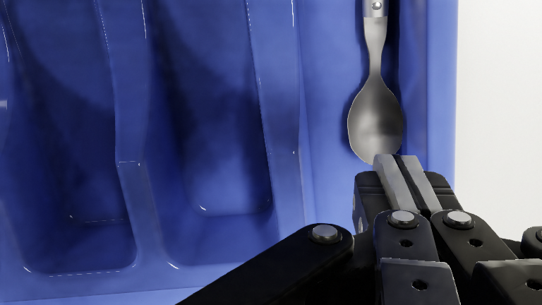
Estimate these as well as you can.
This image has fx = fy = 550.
Operator: Distance from camera: which is greater, the spot at pixel column 466, row 236 or the spot at pixel column 169, row 225?
Robot: The spot at pixel column 169, row 225.
Operator: How much distance separates the camera from the spot at pixel column 144, row 125?
Robot: 24.7 centimeters.
Operator: How far is the teaspoon at column 384, row 114 from where the picture was taken?
Robot: 26.9 centimeters.
Operator: Of the spot at pixel column 283, row 35 and the spot at pixel column 196, row 215, which lies nearer to the camera?
Robot: The spot at pixel column 283, row 35.
Operator: Depth estimate for the spot at pixel column 504, row 176, please.
Robot: 28.4 centimeters.
Operator: what is distance of the spot at pixel column 462, row 174 to the camera
Robot: 28.5 centimeters.
